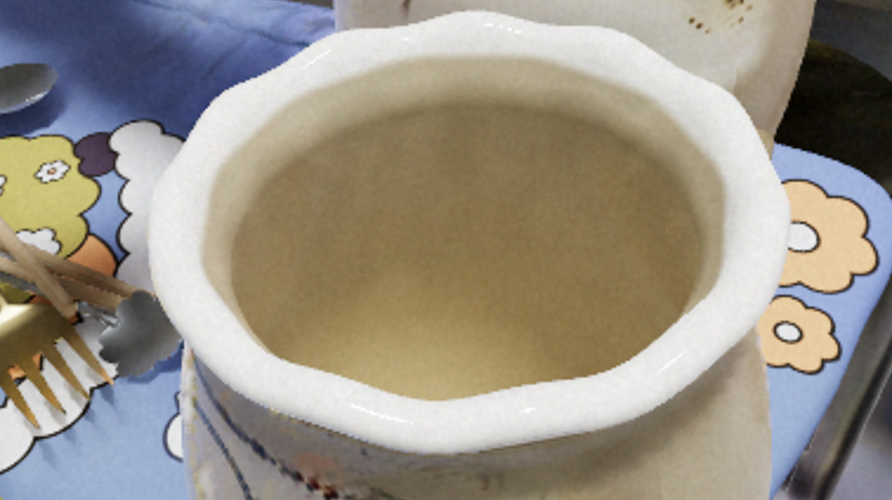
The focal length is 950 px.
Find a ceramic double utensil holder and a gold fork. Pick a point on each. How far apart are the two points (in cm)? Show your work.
Ceramic double utensil holder: at (451, 175), depth ≈ 16.1 cm
Gold fork: at (31, 321), depth ≈ 27.8 cm
Offset across the image ≈ 11.7 cm
Depth offset = 27.8 − 16.1 = 11.7 cm
Distance = √(offset across the image² + depth offset²) = √(11.7² + 11.7²) = 16.5 cm
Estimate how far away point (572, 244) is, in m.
0.168
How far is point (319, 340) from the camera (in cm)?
18.1
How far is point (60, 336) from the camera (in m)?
0.271
